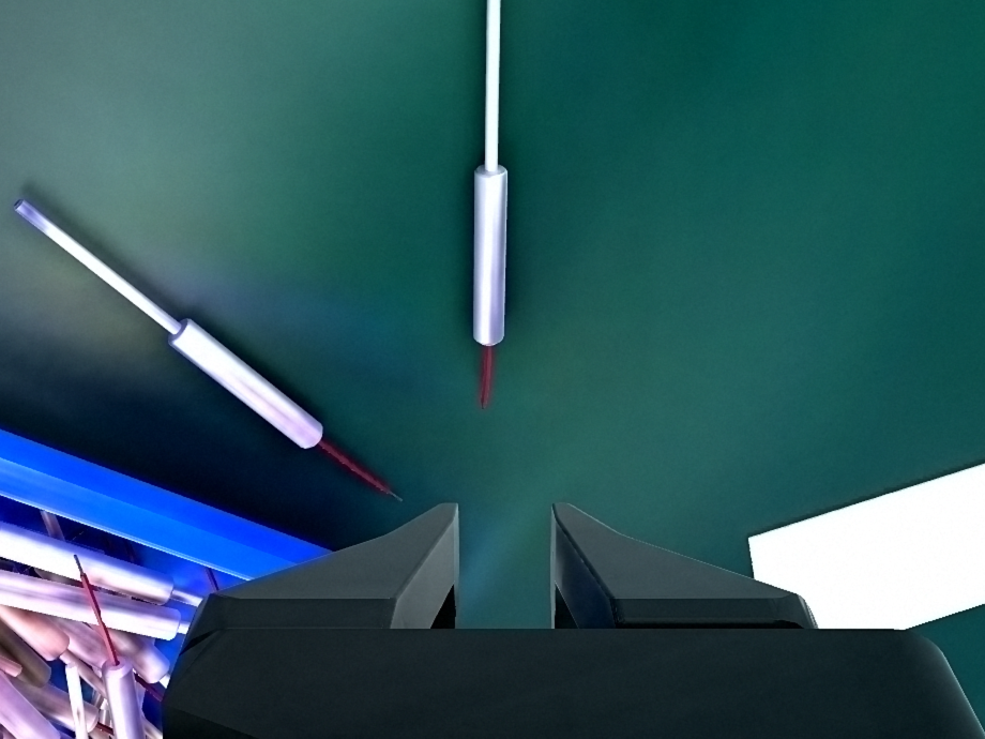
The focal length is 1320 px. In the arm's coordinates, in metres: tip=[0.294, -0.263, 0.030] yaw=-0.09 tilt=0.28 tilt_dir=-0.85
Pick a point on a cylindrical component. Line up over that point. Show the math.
Cylindrical component: pixel (491, 308)
Spot straight below the gripper: (436, 320)
Error right in the picture ≈ 0.010 m
Error up in the picture ≈ 0.005 m
Picture right, in the arm's axes = (cos(yaw), sin(yaw)) = (cos(-0.09), sin(-0.09)) = (0.996, -0.090)
Picture up, in the arm's axes = (-sin(yaw), cos(yaw)) = (0.090, 0.996)
Move = error right * picture right + error up * picture up = 0.010 * (0.996, -0.090) + 0.005 * (0.090, 0.996) = (0.010, 0.004) m
Goal = tip + move = (0.294, -0.263) + (0.010, 0.004) = (0.304, -0.259) m
Length of the move = sqrt(0.010^2 + 0.004^2) = 0.011 m
Lined up before moving (within 0.02 m)? 0.011 < 0.02, so yes
